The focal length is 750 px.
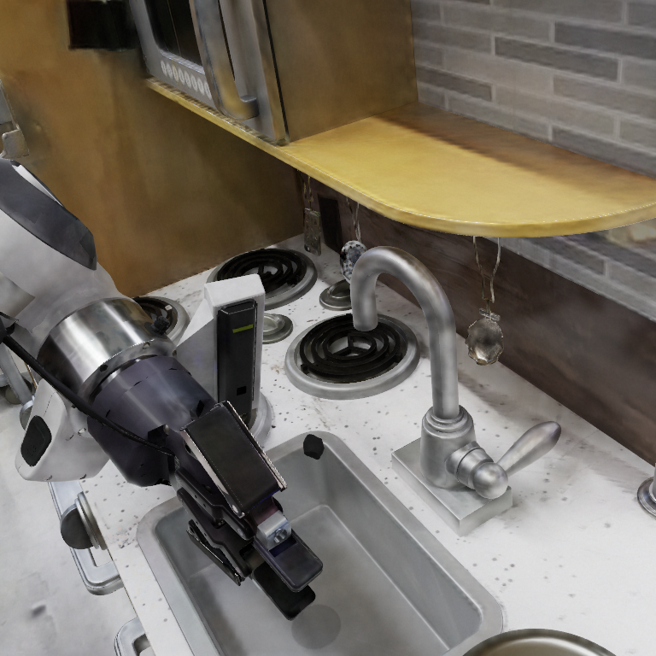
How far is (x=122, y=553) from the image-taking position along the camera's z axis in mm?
583

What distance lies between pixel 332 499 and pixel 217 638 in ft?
0.502

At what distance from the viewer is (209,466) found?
41.0 centimetres

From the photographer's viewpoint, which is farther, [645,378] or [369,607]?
[369,607]

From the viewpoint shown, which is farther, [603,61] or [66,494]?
[66,494]

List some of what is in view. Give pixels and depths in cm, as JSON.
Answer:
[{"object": "tap spout", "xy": [440, 381], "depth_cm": 52.7}, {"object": "faucet handle", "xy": [542, 436], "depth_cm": 54.0}, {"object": "hanging utensil", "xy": [317, 216], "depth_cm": 81.2}]

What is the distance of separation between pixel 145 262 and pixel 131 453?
1.595 feet

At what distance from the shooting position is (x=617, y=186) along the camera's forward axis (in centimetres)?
44.0

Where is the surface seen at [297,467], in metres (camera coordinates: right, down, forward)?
(-0.026, 0.122, 0.657)

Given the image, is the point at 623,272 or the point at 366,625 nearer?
the point at 623,272

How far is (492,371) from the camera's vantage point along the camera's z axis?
0.705 meters

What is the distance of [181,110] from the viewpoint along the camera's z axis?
847 millimetres

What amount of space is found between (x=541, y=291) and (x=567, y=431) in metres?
0.119

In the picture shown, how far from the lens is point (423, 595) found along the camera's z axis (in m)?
0.565

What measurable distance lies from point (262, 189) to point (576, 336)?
0.476m

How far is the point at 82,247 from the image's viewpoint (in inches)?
19.15

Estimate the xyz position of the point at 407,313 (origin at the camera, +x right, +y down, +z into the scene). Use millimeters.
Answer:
(85, -16, 806)

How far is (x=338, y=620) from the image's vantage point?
58.3 centimetres
